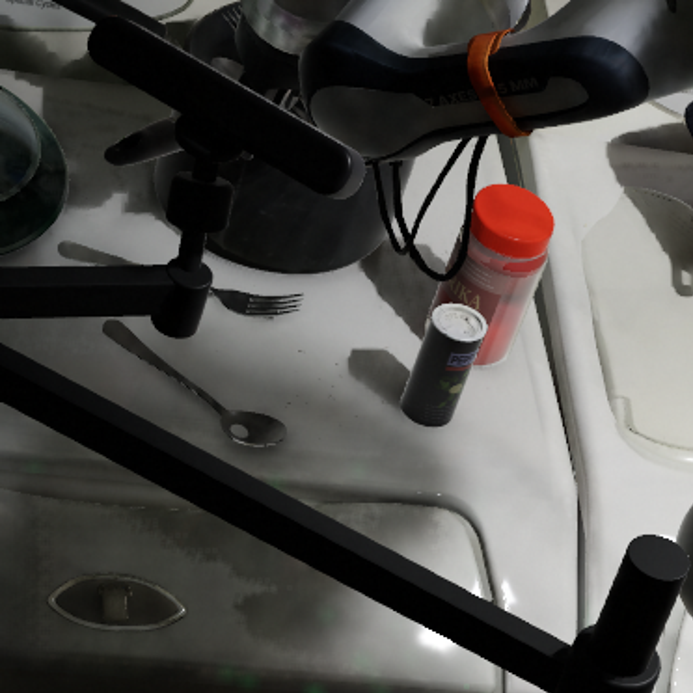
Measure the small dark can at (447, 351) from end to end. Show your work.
True size ≈ 9.6 cm
Opposite edges: (421, 424), (465, 305)
Apparent size = √((465 − 421)² + (424 − 305)²) = 127 px
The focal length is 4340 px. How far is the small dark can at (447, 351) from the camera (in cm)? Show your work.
Depth = focal length × true size ÷ apparent size = 4340 × 9.6 ÷ 127 = 328.1 cm
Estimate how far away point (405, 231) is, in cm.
287.9
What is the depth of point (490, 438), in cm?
319.1
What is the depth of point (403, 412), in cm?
318.2
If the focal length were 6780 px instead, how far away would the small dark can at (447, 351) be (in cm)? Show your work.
Depth = focal length × true size ÷ apparent size = 6780 × 9.6 ÷ 127 = 512.5 cm
